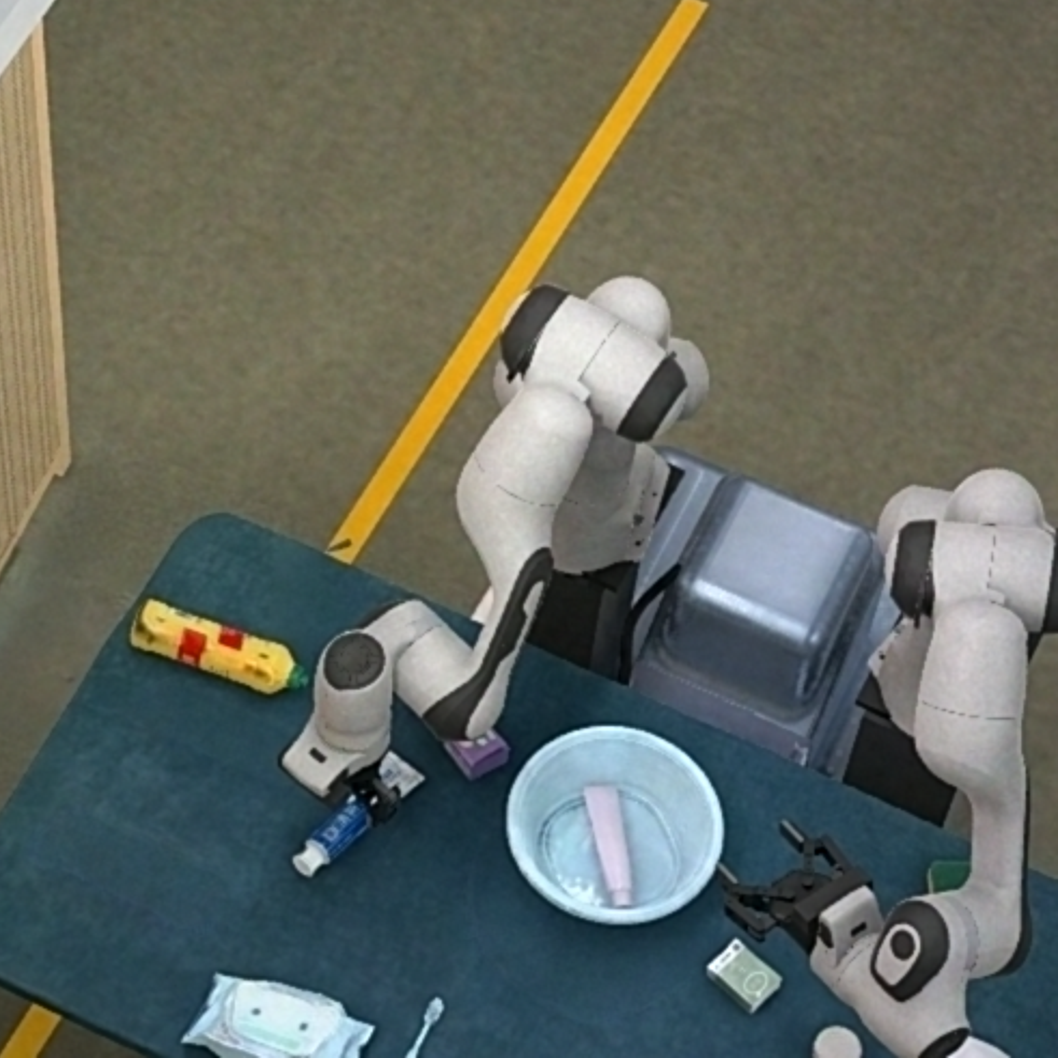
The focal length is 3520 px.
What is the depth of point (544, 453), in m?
3.819
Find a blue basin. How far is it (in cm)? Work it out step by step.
Location: (666, 796)
Endpoints: (506, 825), (724, 825)
Span in the image = 724 - 506 = 218 px
Physical span: about 25.9 cm
Distance = focal length * physical span / span in the image = 3520 * 25.9 / 218 = 418.2 cm
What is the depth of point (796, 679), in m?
4.486
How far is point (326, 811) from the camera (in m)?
4.274
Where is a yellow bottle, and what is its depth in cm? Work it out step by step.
Location: (177, 636)
Endpoints: (136, 620), (288, 674)
Span in the image = sqrt((288 - 136)^2 + (674 - 620)^2) = 161 px
Physical span: about 20.1 cm
Distance = focal length * physical span / span in the image = 3520 * 20.1 / 161 = 439.5 cm
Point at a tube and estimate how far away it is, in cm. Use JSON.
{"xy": [610, 830], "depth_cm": 424.6}
